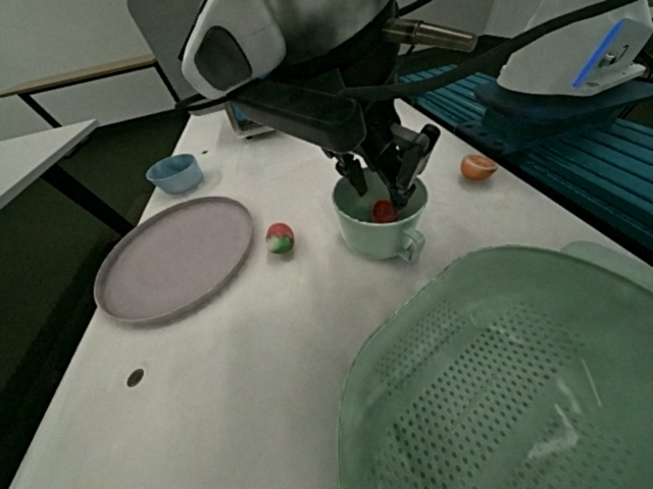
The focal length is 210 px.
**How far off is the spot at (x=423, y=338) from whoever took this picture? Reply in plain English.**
227 mm.

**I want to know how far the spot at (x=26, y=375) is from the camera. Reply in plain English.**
Depth: 1037 mm.

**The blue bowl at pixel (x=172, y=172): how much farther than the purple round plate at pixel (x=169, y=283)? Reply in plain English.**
It's 206 mm deeper.

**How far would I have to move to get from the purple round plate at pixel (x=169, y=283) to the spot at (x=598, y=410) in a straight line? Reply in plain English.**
The distance is about 510 mm.

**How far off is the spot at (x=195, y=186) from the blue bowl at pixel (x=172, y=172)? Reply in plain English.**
Just about 99 mm.

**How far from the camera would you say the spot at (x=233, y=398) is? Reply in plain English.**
228 mm from the camera.

